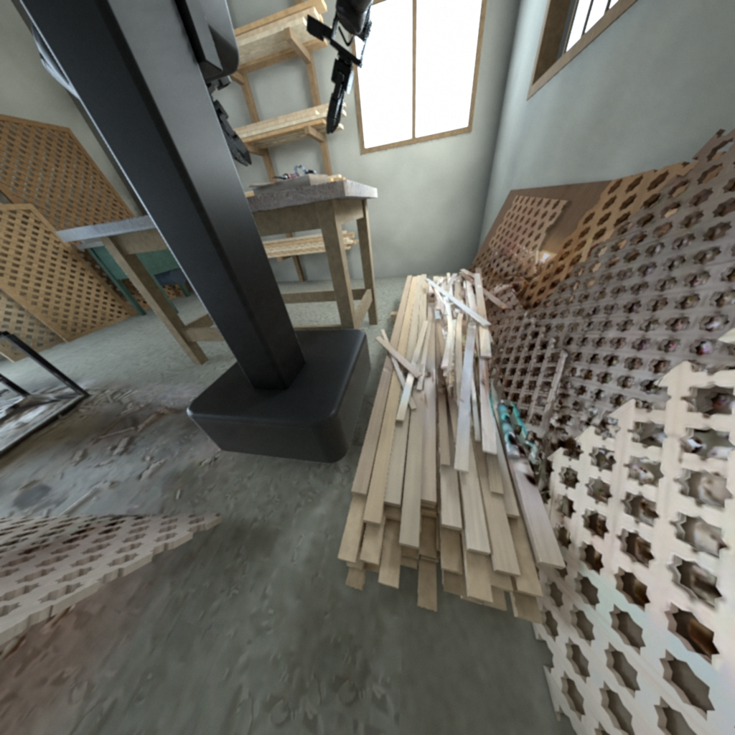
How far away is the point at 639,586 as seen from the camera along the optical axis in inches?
14.24

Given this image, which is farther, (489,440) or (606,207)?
(606,207)

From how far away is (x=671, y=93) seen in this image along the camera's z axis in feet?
2.043

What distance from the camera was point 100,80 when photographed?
0.360 m

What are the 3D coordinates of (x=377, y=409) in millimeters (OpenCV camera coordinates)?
(38, 154, 784)

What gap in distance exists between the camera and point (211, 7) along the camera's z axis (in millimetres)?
452

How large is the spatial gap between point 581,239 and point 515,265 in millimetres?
439

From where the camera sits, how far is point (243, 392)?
2.610ft

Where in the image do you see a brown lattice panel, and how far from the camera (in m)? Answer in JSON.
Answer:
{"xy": [488, 261], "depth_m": 1.523}

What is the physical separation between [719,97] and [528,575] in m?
1.212

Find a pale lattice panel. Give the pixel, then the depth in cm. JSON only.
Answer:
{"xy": [666, 580], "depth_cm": 31.6}

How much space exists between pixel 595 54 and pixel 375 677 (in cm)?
226.2

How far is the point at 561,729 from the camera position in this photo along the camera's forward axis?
0.406 meters

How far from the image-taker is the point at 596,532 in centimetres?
44.2

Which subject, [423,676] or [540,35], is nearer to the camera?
[423,676]

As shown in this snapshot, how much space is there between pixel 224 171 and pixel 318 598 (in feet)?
3.673

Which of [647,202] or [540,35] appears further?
[540,35]

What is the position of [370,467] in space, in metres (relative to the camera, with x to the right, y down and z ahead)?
(0.007, 0.293, 0.623)

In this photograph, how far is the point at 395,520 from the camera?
55.1 centimetres
